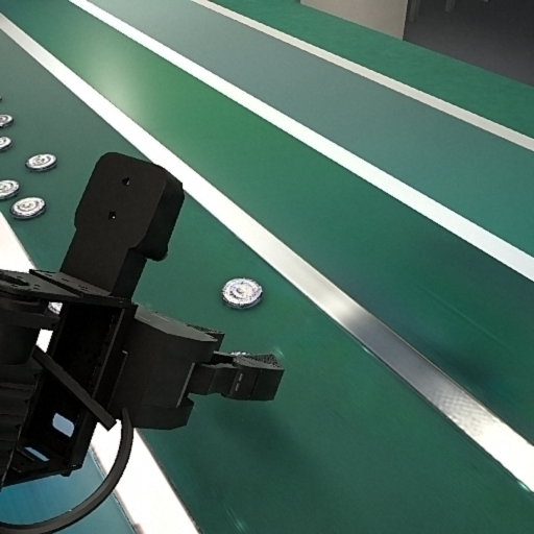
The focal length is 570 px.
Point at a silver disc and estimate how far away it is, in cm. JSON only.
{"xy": [45, 163], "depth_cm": 86.8}
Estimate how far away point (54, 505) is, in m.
0.460
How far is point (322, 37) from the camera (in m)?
1.335
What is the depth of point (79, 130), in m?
0.968
